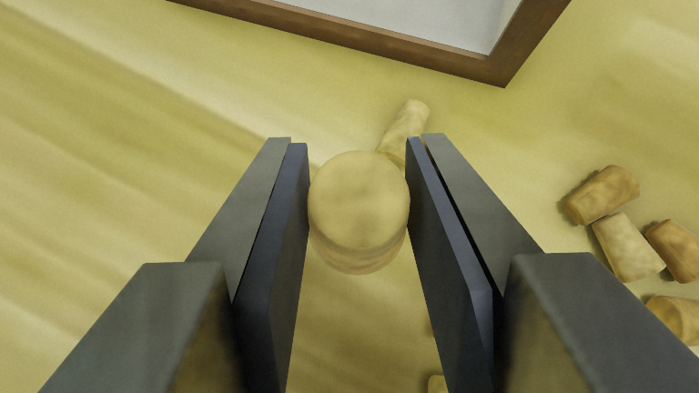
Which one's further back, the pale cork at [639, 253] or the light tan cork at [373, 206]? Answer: The pale cork.
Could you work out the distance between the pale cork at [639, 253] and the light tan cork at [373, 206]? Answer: About 18.6 centimetres.
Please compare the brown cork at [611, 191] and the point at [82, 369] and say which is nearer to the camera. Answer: The point at [82, 369].
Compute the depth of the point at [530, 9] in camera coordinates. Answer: About 16.6 centimetres.
